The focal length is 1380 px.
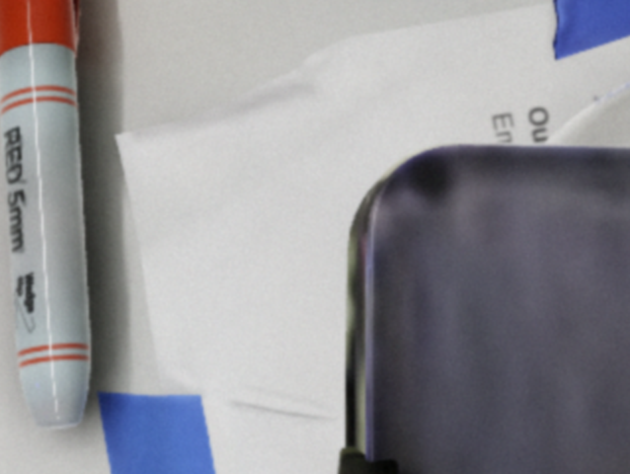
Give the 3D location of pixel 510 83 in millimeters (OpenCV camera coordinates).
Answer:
(48, -37, 339)

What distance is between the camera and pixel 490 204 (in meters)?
0.16

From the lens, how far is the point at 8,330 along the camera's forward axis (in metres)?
0.33

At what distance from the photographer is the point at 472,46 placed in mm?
342

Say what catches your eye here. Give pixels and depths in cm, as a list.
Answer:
- marker [40, 153]: 31.7 cm

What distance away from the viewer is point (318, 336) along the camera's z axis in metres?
0.33

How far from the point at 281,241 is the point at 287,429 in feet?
0.15

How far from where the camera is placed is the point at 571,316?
6.31 inches

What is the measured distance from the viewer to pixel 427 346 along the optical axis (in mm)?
160

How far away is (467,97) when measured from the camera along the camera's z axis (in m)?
0.34

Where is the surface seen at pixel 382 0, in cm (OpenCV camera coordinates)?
(1.7, -5.8, 34.5)

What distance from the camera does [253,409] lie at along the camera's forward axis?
0.32 meters
